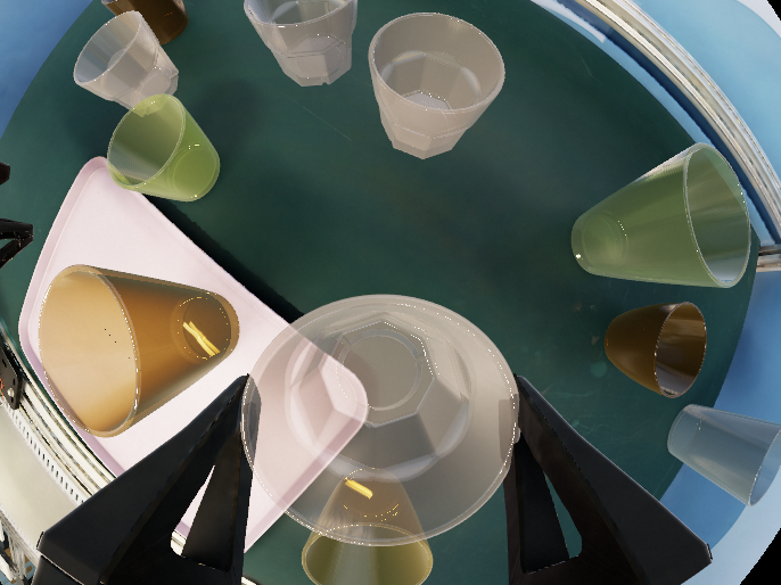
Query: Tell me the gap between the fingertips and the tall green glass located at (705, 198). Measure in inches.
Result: 9.7
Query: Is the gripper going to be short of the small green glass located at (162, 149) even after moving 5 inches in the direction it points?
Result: Yep.
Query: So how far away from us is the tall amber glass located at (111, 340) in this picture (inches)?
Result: 6.6
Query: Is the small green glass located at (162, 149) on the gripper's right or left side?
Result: left
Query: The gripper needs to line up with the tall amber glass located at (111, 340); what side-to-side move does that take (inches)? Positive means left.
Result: +6.8
